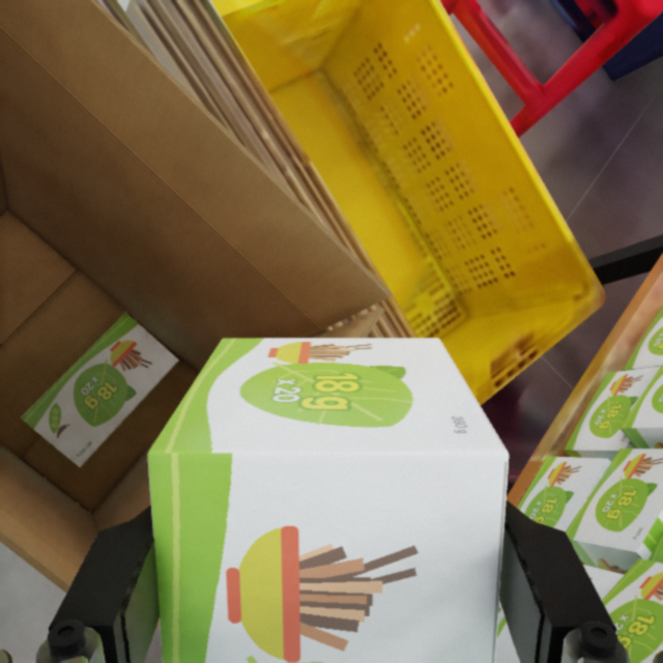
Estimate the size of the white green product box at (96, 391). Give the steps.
Real size ≈ 13.9 cm
Opposite edges: (49, 443), (150, 334)
Size in the image = √((150 - 49)² + (443 - 334)²) = 149 px
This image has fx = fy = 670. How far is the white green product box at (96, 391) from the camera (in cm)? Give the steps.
Depth = focal length · real size / size in the image = 670 · 13.9 / 149 = 62.5 cm
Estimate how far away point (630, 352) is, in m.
0.648
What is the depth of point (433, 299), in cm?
120.5
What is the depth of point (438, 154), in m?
1.069
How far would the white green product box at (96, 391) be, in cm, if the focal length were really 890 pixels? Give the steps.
Depth = focal length · real size / size in the image = 890 · 13.9 / 149 = 83.0 cm
